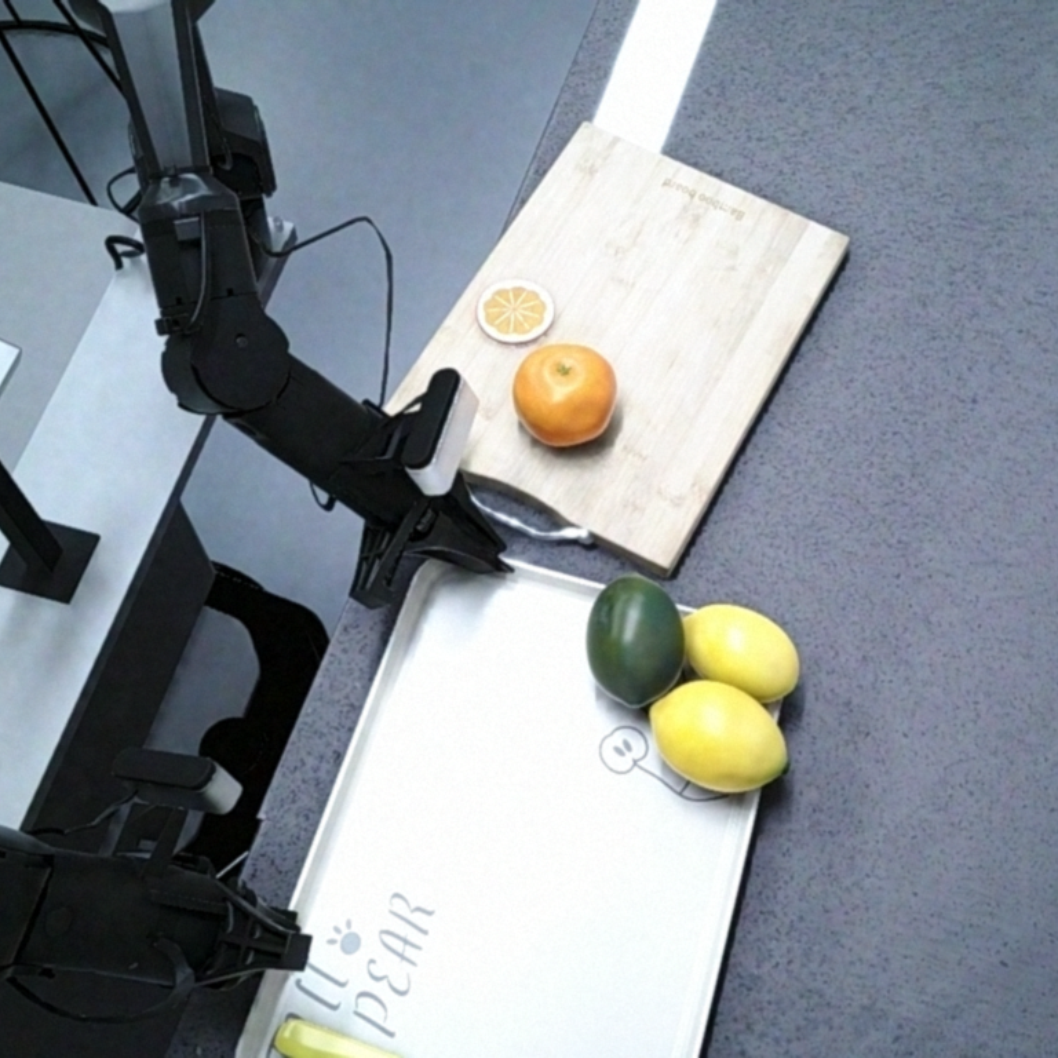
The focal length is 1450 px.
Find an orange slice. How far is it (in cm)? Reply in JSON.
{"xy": [521, 302], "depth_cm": 106.8}
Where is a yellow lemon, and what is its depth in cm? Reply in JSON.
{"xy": [751, 747], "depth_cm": 88.2}
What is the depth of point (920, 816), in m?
0.94
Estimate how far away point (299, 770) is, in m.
0.92
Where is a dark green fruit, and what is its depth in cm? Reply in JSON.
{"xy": [620, 616], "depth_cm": 91.2}
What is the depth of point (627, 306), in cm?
107.8
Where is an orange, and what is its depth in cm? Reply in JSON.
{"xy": [561, 383], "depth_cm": 97.9}
